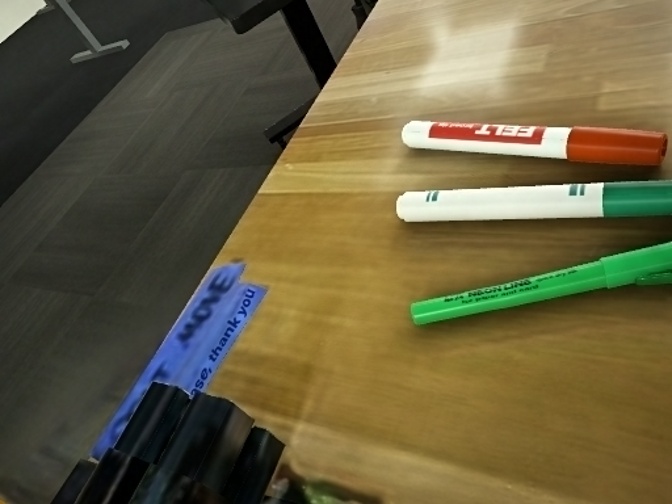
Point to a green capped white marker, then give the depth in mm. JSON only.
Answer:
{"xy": [460, 208], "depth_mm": 243}

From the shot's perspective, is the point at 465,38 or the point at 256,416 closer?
the point at 256,416

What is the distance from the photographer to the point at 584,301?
7.92 inches

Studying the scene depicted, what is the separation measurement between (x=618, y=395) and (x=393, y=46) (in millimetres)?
305

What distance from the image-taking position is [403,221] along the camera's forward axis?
271 millimetres

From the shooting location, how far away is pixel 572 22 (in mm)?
320

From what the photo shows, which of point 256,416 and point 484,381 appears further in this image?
point 256,416

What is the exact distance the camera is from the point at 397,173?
0.298 m

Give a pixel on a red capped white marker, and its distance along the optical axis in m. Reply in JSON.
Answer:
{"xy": [524, 141], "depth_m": 0.253}

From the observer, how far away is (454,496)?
176 mm

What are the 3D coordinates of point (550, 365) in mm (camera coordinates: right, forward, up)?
(78, 191, -41)

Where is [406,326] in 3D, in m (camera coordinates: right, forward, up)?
(0.031, 0.228, -0.032)

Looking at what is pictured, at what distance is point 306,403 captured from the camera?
22.4 cm

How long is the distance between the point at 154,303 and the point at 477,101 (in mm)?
1471

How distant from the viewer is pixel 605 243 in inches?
8.40

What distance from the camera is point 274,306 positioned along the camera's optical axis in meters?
0.271

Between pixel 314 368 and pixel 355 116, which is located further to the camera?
pixel 355 116

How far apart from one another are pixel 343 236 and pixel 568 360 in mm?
132

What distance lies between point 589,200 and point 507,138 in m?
0.059
